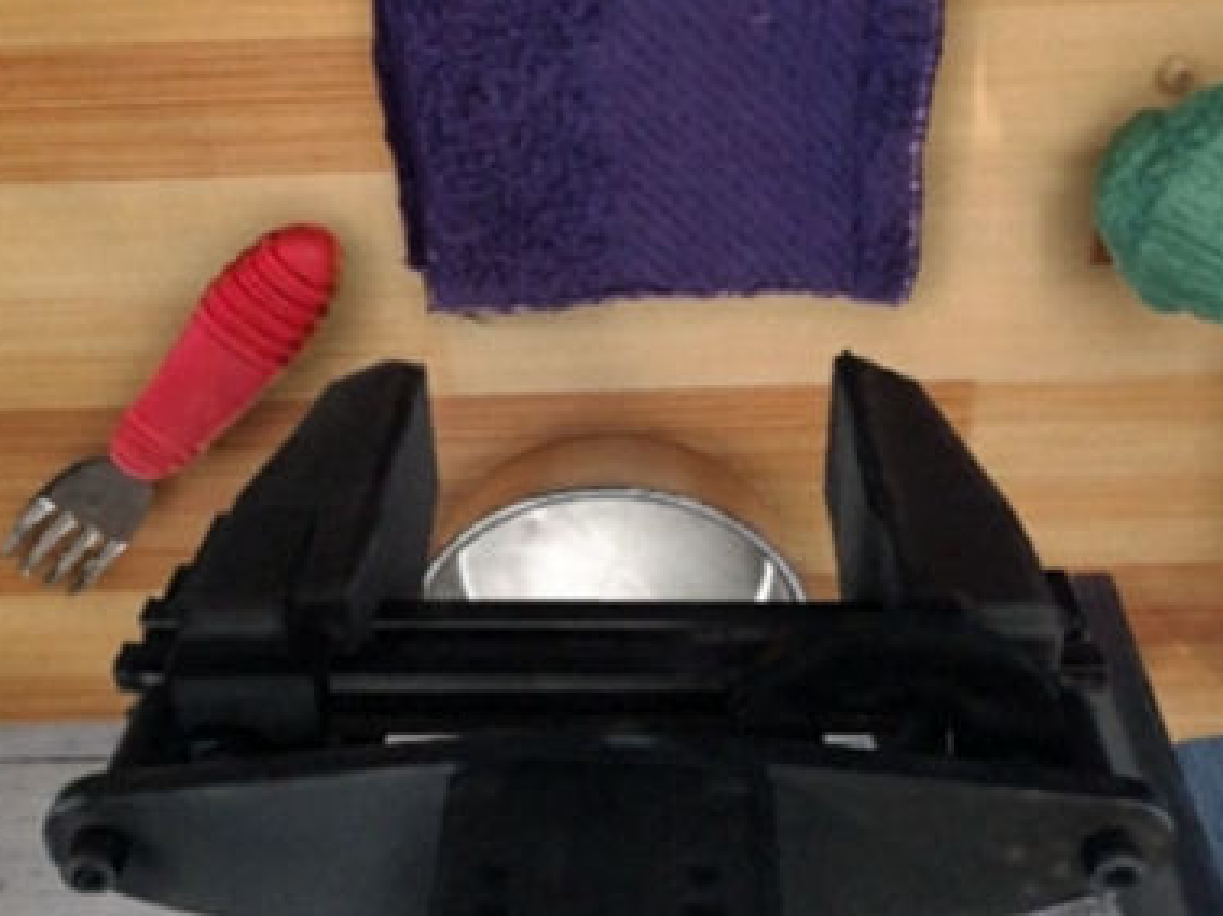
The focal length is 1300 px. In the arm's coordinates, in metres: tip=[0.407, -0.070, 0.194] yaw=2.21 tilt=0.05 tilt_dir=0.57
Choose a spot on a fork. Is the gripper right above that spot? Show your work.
Fork: at (215, 383)
Spot straight below the gripper: (635, 106)
Offset right in the image ≈ -0.095 m
Offset up in the image ≈ -0.063 m
Image right, in the arm's axes = (cos(yaw), sin(yaw)) = (cos(2.21), sin(2.21)) = (-0.597, 0.803)
Image up, in the arm's axes = (-sin(yaw), cos(yaw)) = (-0.803, -0.597)
Move = offset right × image right + offset up × image up = -0.095 × (-0.597, 0.803) + (-0.063) × (-0.803, -0.597) = (0.107, -0.039) m
Goal = tip + move = (0.407, -0.070) + (0.107, -0.039) = (0.514, -0.109) m
Distance to move = √(0.107² + (-0.039)²) = 0.114 m
Lined up (within 0.02 m)? 0.114 ≥ 0.02, so no
